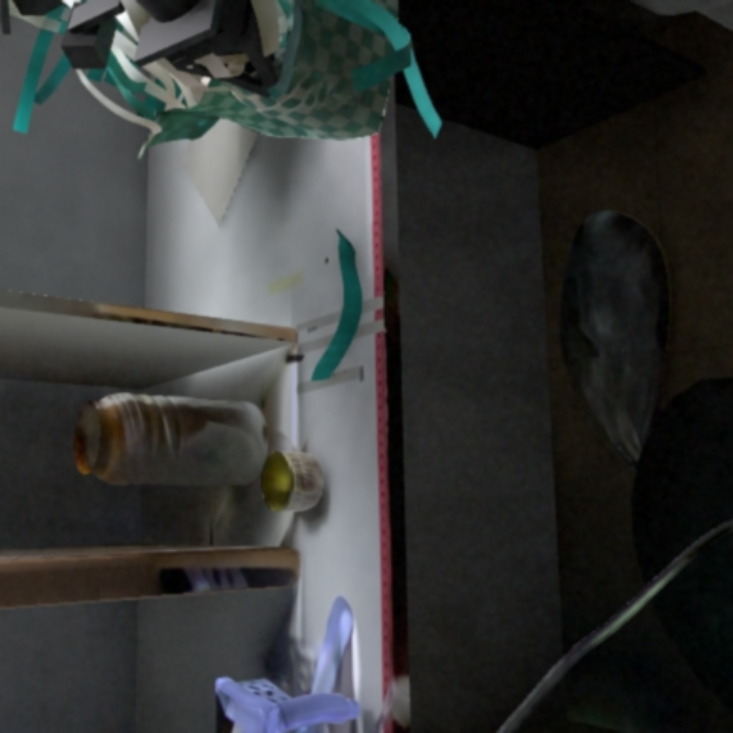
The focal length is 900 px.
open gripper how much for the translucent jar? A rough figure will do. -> I'd say 8 cm.
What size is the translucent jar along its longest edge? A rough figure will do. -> Looks like 18 cm.
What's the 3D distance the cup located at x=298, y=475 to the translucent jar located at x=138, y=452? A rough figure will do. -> Best guess: 15 cm.
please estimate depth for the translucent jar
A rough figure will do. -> About 80 cm from the camera.
